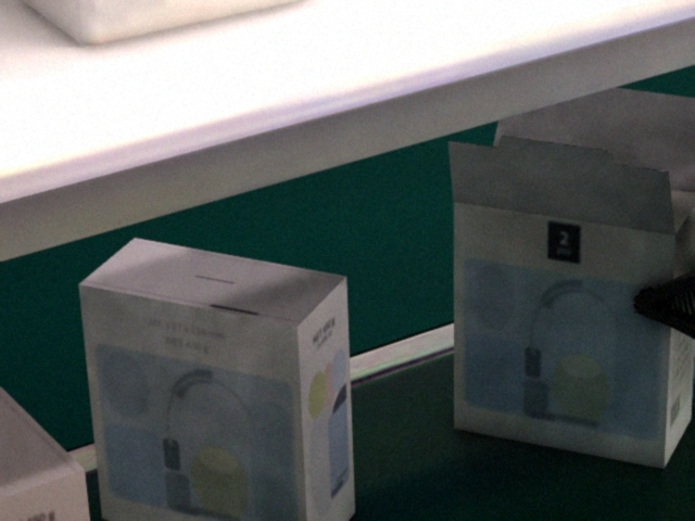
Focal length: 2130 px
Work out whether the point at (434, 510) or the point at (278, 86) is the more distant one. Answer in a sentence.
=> Comparing how far the point at (434, 510) and the point at (278, 86) are from the camera, the farther is the point at (434, 510).
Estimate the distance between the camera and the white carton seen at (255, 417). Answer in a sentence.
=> From the viewpoint of this photo, the white carton seen at (255, 417) is 161 cm away.
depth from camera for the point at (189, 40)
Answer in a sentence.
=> The distance from the camera to the point at (189, 40) is 140 cm.
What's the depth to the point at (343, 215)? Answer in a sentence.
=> The camera depth at the point at (343, 215) is 222 cm.
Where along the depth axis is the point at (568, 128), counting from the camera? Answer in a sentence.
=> The distance from the camera to the point at (568, 128) is 180 cm.
